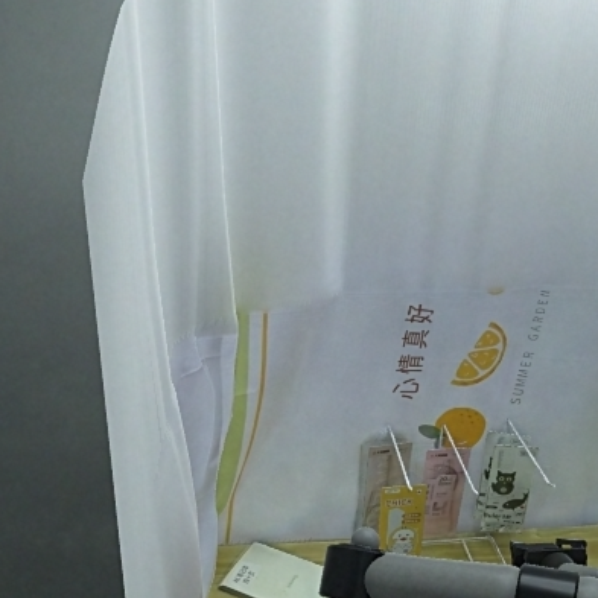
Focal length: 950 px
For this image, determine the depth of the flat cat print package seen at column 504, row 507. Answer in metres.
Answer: 1.78 m
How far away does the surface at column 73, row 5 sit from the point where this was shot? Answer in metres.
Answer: 1.59 m
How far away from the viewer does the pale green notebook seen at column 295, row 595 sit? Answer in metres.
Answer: 1.70 m
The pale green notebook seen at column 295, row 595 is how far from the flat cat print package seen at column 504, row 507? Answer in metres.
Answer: 0.43 m
